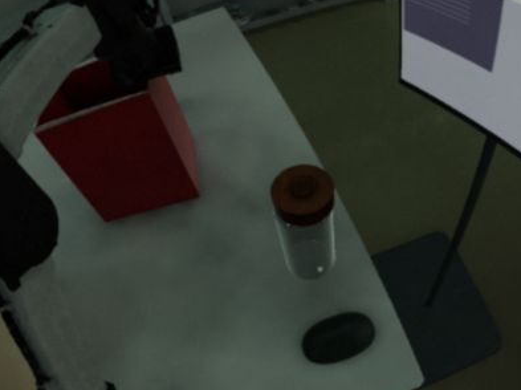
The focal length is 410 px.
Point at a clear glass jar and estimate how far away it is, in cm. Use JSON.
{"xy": [317, 239], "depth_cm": 51.8}
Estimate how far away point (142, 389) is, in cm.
59.1
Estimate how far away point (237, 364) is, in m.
0.574
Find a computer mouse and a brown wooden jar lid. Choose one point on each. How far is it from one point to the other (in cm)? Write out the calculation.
Computer mouse: pixel (326, 345), depth ≈ 52.2 cm
Brown wooden jar lid: pixel (305, 190), depth ≈ 48.7 cm
Gap in the image plane ≈ 20.8 cm
Depth gap = 52.2 - 48.7 = 3.5 cm
Total distance = sqrt(gap in the image plane^2 + depth gap^2) = sqrt(20.8^2 + 3.5^2) = 21.1 cm
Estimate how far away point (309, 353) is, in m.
0.537
